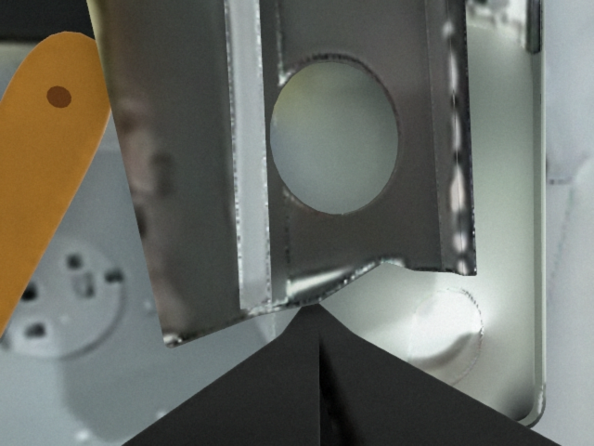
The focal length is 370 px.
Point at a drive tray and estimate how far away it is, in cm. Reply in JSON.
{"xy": [214, 59], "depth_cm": 7.9}
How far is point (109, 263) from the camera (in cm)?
9.1
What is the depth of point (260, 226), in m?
0.08
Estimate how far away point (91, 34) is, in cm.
8.5
